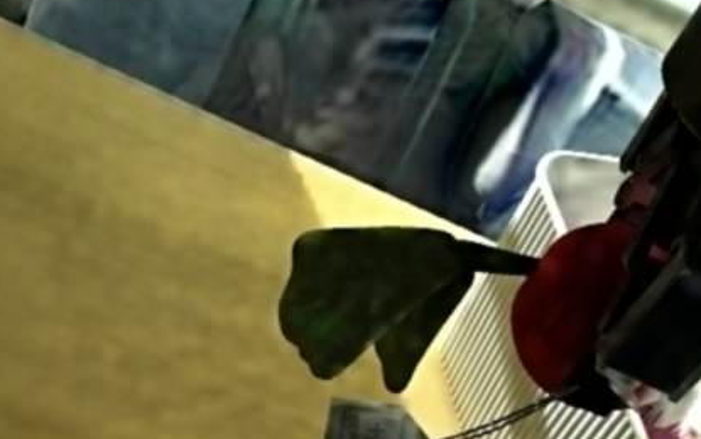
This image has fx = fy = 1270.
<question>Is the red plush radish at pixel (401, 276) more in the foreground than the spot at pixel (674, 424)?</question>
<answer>yes</answer>
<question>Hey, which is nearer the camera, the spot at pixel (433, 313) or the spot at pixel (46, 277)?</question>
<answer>the spot at pixel (433, 313)</answer>
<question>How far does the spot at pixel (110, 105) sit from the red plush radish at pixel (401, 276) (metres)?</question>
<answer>0.383 meters</answer>
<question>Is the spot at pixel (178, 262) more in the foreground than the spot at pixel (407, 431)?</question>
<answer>no</answer>
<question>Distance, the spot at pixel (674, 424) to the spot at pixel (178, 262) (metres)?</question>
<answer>0.303 meters</answer>
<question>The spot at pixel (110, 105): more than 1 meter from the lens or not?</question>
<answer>no</answer>
